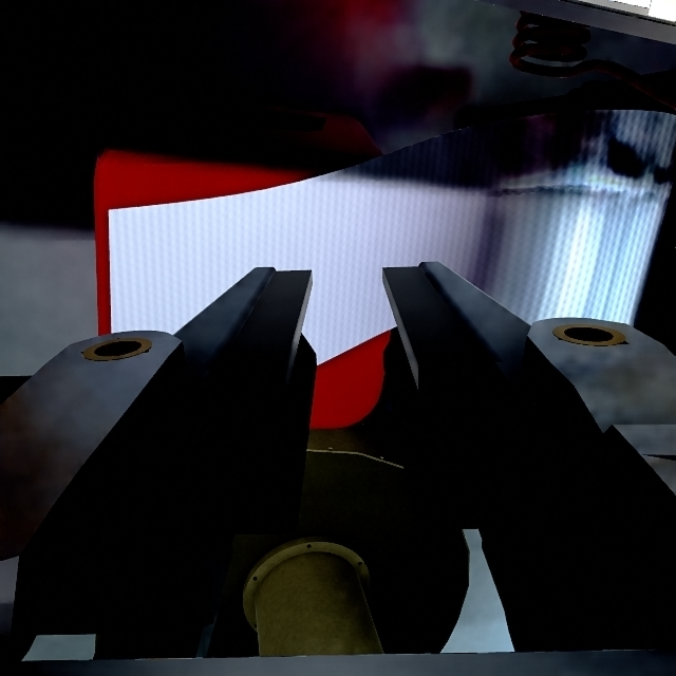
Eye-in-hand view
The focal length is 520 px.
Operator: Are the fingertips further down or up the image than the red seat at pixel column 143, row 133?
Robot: down
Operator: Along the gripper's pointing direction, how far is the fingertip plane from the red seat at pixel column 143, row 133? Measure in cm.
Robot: 36.7 centimetres
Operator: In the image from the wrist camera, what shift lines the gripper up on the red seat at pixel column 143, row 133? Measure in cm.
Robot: 17.1 centimetres left, then 5.2 centimetres up
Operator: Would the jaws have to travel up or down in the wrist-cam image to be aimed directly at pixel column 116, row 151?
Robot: up
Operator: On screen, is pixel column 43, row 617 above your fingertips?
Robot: no
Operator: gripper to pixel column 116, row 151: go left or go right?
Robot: left
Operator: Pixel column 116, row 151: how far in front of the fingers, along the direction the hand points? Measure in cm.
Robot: 36.0 centimetres
